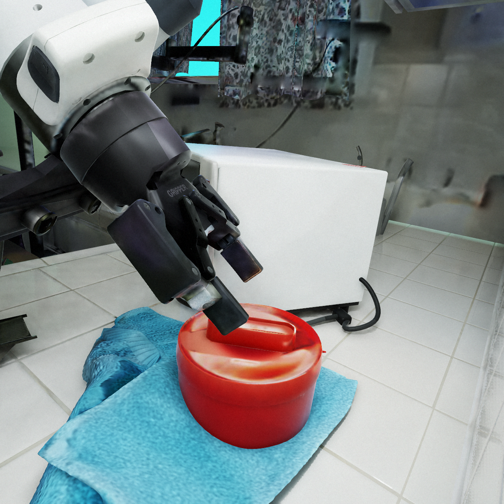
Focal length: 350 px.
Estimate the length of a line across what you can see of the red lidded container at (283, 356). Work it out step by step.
Real span ≈ 12.9 cm
Edges: (225, 442), (262, 304)
Span in pixels = √((262 − 225)² + (442 − 304)²) = 143 px
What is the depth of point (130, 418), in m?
0.248
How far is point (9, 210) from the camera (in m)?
0.226
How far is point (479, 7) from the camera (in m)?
0.886
